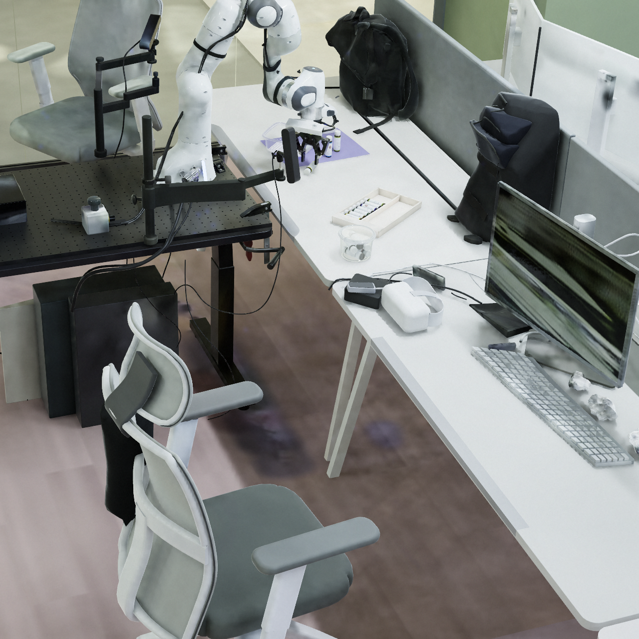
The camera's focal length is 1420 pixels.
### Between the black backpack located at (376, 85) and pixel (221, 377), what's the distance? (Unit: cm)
roughly 128 cm

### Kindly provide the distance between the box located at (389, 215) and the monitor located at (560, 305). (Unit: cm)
I get 106 cm.

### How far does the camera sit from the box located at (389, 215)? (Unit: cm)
Its depth is about 481 cm.

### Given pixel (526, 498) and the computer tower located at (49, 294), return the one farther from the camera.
Probably the computer tower located at (49, 294).

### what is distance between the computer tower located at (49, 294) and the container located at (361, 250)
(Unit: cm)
Just about 108 cm.

